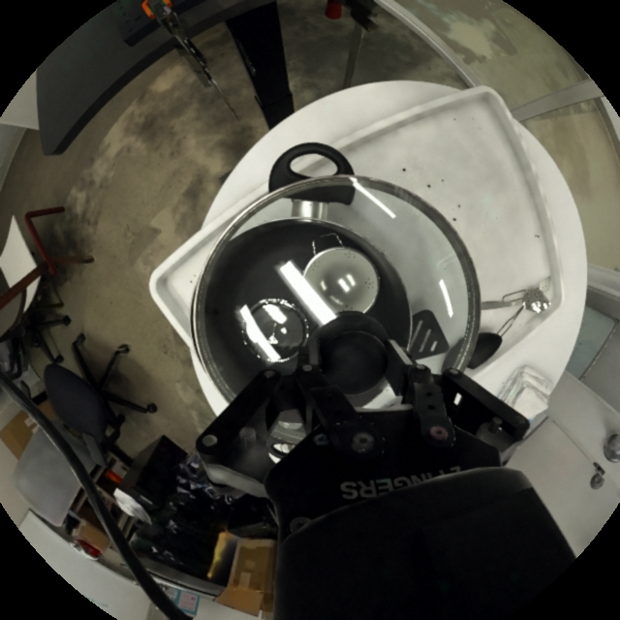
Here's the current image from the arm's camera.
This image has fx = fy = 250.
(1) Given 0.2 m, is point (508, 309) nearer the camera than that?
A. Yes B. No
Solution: B. No
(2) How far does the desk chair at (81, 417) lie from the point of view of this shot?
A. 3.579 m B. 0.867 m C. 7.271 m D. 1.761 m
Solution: B. 0.867 m
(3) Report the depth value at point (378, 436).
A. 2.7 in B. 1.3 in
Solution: A. 2.7 in
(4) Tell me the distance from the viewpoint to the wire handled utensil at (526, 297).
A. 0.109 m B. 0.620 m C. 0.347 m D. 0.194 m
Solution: C. 0.347 m
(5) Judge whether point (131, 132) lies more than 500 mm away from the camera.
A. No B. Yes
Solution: B. Yes
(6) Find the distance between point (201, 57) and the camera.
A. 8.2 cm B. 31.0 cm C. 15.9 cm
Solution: C. 15.9 cm
